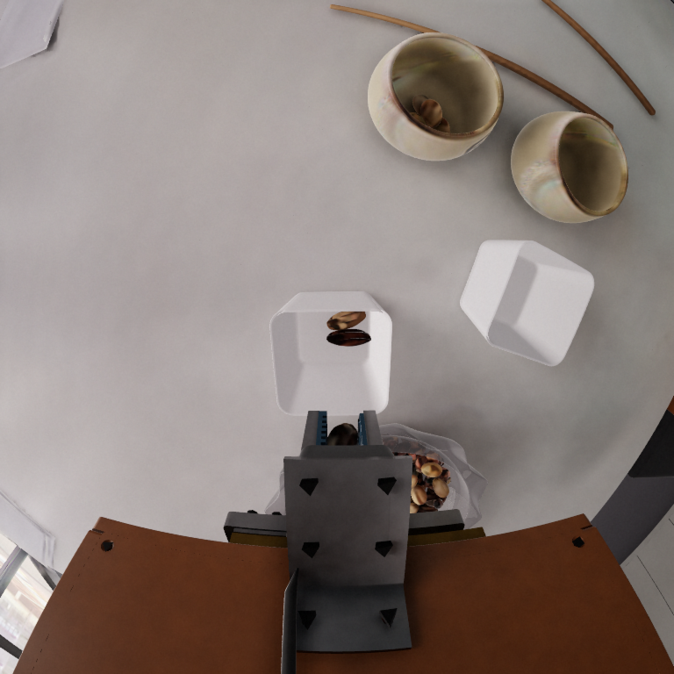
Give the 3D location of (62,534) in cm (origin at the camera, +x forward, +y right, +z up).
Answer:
(37.2, -46.6, -33.5)

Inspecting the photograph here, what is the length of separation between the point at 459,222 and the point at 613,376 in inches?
9.14

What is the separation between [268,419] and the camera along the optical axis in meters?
0.27

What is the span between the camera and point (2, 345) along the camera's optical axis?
0.825ft

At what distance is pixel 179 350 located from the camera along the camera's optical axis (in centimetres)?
25.1

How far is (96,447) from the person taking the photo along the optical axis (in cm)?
29.2

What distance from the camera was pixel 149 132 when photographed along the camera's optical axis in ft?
0.63

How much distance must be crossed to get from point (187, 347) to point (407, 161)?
0.699ft

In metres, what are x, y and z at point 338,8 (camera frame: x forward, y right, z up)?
(0.158, 0.001, 0.229)

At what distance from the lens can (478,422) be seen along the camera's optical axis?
0.27m

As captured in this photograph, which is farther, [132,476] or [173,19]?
[132,476]

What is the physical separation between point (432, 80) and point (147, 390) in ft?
1.08

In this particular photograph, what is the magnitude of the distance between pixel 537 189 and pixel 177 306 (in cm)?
26.3

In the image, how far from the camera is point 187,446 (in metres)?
0.28

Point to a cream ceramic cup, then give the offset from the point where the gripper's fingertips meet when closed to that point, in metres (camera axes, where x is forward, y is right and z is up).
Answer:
(547, 151), offset (-0.017, 0.118, 0.153)

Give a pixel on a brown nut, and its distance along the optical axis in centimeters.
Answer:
(334, 338), 22.6 centimeters

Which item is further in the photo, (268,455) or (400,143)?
(268,455)

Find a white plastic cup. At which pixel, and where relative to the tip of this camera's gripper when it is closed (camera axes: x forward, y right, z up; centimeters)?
(525, 277), offset (6.2, 14.0, 9.2)

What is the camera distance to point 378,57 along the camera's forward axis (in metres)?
0.18

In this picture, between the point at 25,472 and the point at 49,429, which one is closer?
the point at 49,429

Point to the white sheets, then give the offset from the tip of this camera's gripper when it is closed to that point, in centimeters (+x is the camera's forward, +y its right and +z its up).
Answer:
[14,527], offset (22.3, -66.5, -34.3)
